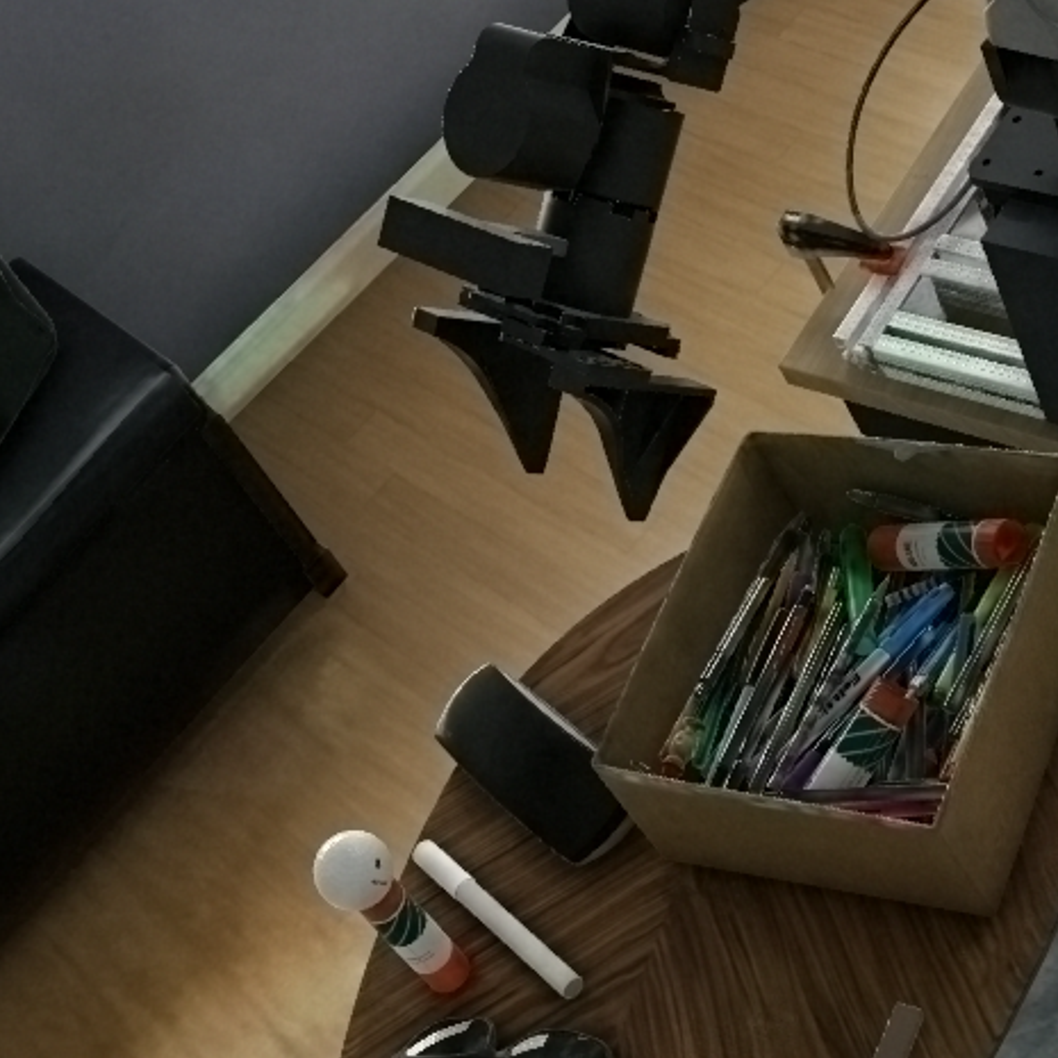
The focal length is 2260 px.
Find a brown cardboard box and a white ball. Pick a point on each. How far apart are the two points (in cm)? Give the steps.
Brown cardboard box: at (820, 852), depth: about 118.0 cm
White ball: at (351, 872), depth: about 118.2 cm
Offset in the image plane: about 24.6 cm
Depth offset = 118.2 - 118.0 = 0.2 cm
Total distance = sqrt(offset in the image plane^2 + depth offset^2) = sqrt(24.6^2 + 0.2^2) = 24.6 cm
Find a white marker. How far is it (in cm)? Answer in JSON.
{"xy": [515, 940], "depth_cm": 126.9}
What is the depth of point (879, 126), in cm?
297.5
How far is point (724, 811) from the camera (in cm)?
117.8
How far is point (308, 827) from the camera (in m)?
2.68
